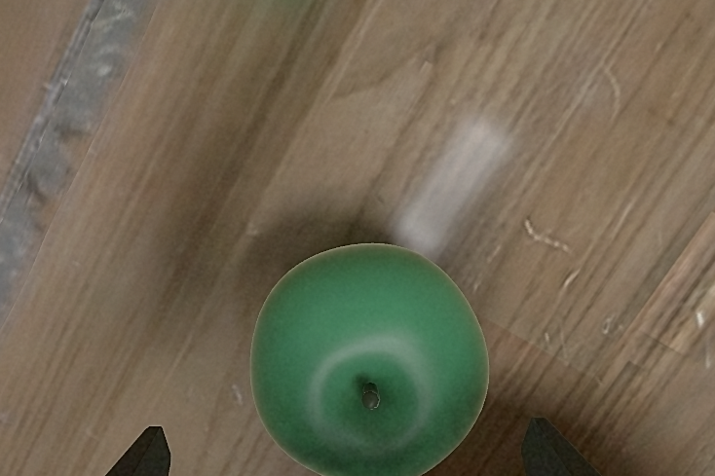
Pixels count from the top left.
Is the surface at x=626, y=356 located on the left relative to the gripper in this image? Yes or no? No.
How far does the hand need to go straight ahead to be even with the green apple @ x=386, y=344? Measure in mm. Along where the gripper points, the separation between its tips and the green apple @ x=386, y=344 is 11 mm.
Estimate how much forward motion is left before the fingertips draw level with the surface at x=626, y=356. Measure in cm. Along the tool axis, the surface at x=626, y=356 sits beyond the tool tip by 5.7 cm.
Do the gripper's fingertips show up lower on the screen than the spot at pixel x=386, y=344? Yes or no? Yes.
